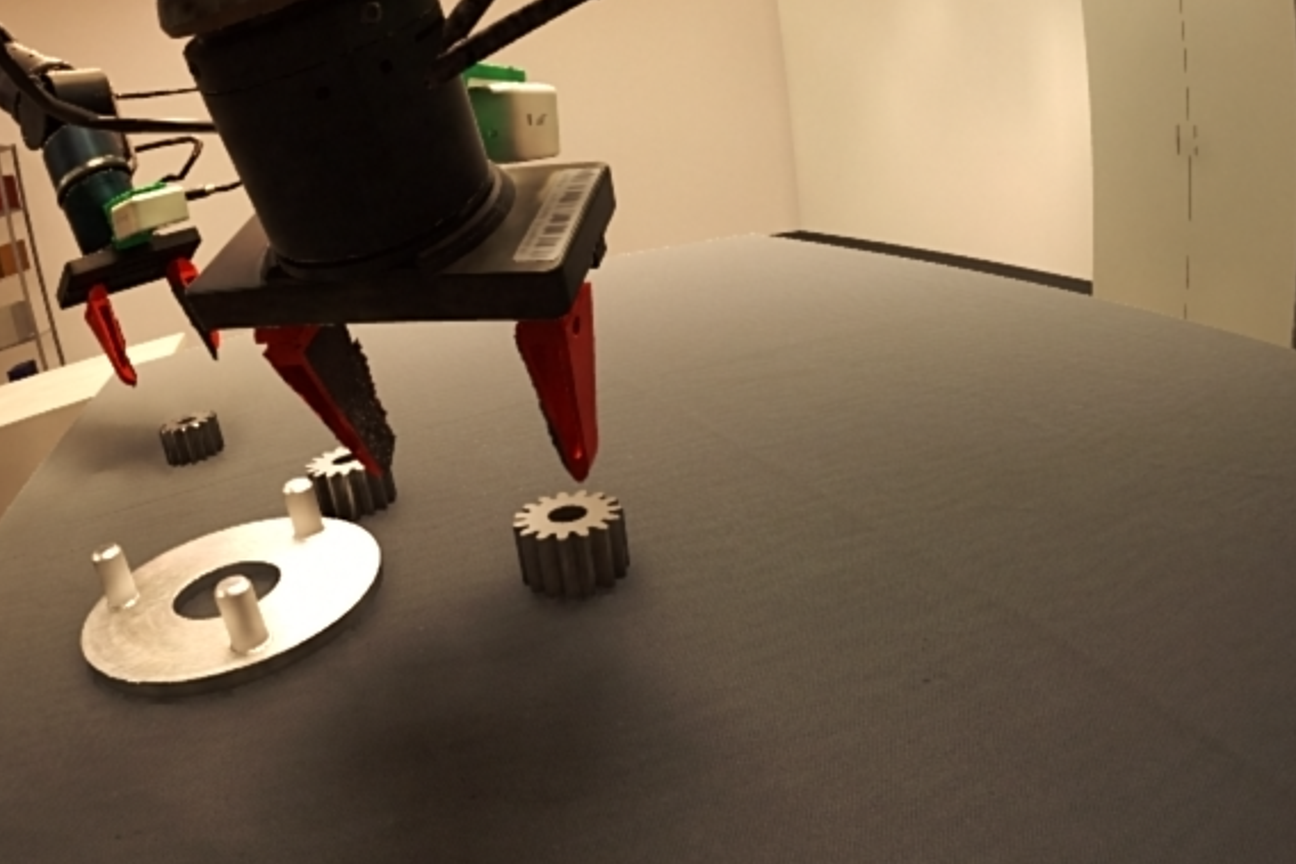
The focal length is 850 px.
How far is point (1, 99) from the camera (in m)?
0.574
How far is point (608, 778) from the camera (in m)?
0.223
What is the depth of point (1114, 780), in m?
0.184
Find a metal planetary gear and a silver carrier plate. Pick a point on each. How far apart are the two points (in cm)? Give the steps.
Metal planetary gear: at (562, 561), depth ≈ 30.7 cm
Silver carrier plate: at (133, 639), depth ≈ 30.7 cm
Offset across the image ≈ 17.7 cm
Depth offset = 30.7 - 30.7 = 0.0 cm
Straight-line distance = √(offset across the image² + depth offset²) = √(17.7² + 0.0²) = 17.7 cm
